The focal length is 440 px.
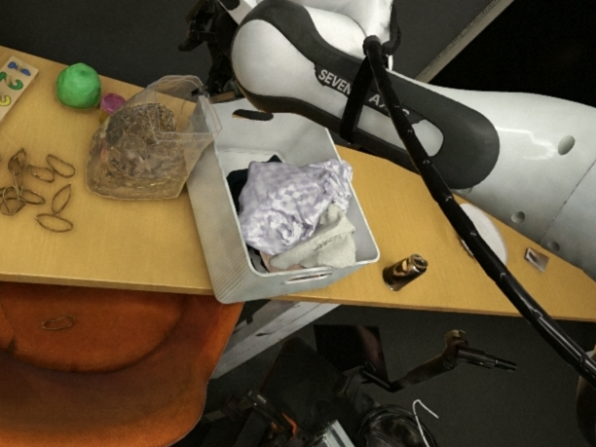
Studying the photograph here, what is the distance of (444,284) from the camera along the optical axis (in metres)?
1.178

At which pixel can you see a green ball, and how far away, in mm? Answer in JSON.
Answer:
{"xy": [71, 91], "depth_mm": 788}

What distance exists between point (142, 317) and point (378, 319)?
1.257 m

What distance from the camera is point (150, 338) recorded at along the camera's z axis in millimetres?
1007

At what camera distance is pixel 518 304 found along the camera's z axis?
209 mm

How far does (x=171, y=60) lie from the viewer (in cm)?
94.4

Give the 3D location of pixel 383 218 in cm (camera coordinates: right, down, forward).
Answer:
(22.7, -1.4, 117.6)

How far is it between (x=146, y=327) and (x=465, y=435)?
5.217 feet

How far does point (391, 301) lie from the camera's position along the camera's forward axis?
1043 mm

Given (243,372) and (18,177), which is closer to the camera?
(18,177)

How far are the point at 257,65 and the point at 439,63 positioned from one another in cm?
83.4

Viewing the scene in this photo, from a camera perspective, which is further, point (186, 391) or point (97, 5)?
point (97, 5)

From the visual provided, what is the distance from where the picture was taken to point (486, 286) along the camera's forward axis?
1.276 meters

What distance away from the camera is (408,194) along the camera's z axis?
4.249 feet

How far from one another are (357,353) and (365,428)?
3.485 ft

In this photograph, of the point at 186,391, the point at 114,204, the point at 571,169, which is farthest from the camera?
the point at 114,204

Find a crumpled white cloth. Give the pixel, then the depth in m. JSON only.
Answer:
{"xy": [341, 249], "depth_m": 0.769}

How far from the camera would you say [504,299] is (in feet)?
4.246

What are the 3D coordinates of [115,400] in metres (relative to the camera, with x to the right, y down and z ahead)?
(-0.295, 0.286, 0.727)
